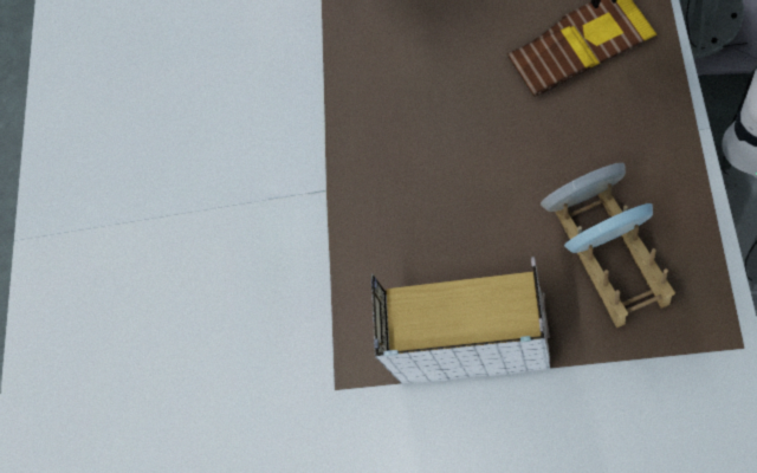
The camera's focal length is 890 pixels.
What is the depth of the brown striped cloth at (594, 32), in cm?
205.5
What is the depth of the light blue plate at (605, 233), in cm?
166.6
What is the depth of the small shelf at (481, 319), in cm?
168.2
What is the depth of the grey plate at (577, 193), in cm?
173.1
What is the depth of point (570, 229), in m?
1.865
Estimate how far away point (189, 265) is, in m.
2.080
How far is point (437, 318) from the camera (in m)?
1.742
